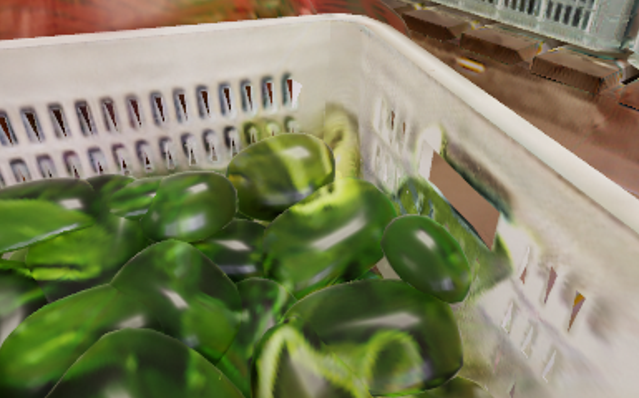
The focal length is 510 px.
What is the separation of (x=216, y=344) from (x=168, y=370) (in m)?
0.043

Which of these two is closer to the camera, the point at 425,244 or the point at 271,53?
the point at 425,244

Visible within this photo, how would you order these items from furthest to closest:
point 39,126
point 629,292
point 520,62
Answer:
1. point 520,62
2. point 39,126
3. point 629,292

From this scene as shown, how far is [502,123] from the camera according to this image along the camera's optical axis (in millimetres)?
247

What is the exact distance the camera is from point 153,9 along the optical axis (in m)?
0.382

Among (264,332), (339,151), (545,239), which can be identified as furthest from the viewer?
(339,151)

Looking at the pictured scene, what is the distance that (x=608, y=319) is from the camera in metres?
0.199

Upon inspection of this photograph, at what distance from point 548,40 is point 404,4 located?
0.300 metres

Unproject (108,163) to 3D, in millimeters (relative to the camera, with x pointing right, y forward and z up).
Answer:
(-154, 381, 26)

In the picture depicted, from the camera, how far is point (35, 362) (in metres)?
0.231

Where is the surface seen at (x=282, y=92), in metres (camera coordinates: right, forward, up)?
(-0.028, 0.397, 0.084)

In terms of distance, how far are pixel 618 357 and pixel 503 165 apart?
97 millimetres

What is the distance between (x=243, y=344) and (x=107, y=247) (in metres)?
0.098

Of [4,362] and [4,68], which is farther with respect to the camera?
[4,68]

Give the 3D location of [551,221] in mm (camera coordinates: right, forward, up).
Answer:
(103, 220, -10)

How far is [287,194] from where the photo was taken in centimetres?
36.1

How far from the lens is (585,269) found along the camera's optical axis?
8.13 inches

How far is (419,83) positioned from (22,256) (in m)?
0.286

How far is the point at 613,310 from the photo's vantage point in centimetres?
19.6

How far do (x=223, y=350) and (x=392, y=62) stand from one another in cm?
21.0

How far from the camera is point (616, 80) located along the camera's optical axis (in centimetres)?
74.8

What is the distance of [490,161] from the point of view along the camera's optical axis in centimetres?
25.6

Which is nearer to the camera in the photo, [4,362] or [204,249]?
[4,362]
